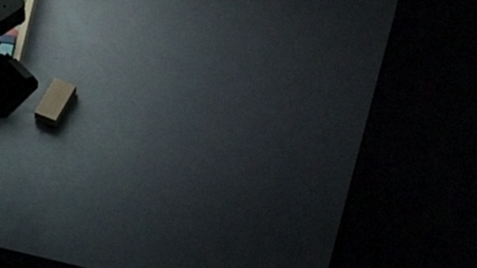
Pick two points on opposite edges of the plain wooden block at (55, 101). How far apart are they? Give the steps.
Physical span ≈ 6.1 cm
Endpoints: (43, 122), (67, 82)
Span in pixels = √((67 − 43)² + (122 − 82)²) = 47 px
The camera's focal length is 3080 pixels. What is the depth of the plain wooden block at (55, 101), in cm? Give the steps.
Depth = focal length × physical span ÷ span in pixels = 3080 × 6.1 ÷ 47 = 399.7 cm
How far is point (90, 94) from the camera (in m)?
3.812
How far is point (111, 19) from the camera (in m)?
3.888
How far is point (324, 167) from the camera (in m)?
3.758
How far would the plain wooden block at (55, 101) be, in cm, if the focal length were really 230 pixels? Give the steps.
Depth = focal length × physical span ÷ span in pixels = 230 × 6.1 ÷ 47 = 29.9 cm
